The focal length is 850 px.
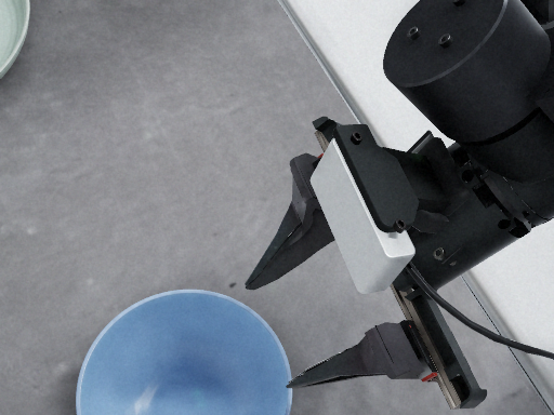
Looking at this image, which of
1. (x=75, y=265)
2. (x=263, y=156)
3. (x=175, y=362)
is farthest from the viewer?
(x=263, y=156)

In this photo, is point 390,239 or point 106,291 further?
point 106,291

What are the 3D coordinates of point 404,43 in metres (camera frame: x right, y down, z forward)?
(0.056, -0.072, 0.372)

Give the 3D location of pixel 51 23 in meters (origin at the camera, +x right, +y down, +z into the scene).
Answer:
(-0.195, -0.160, 0.735)

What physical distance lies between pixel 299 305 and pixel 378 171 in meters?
0.269

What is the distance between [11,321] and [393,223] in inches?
14.25

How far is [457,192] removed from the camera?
396mm

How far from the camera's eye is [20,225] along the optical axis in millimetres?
647

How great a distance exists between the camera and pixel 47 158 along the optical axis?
674 millimetres

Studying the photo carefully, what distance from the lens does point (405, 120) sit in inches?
26.99

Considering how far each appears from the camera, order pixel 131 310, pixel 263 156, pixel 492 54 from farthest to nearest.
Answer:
pixel 263 156, pixel 131 310, pixel 492 54

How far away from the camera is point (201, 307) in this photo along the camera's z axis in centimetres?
57.4

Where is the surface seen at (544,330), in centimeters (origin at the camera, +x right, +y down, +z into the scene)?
(19.1, 8.8, 60.6)

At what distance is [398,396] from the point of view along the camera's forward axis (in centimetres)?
58.9

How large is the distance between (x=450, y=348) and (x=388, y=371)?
0.113 feet

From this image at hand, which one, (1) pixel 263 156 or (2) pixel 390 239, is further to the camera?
(1) pixel 263 156

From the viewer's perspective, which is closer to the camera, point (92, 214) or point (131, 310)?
point (131, 310)

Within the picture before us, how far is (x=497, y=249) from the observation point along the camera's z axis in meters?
0.412

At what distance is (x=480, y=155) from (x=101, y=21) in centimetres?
45.6

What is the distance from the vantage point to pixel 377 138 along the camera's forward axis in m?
0.686

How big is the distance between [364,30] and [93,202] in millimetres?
271

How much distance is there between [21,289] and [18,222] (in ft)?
0.182

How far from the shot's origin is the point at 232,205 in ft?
2.151
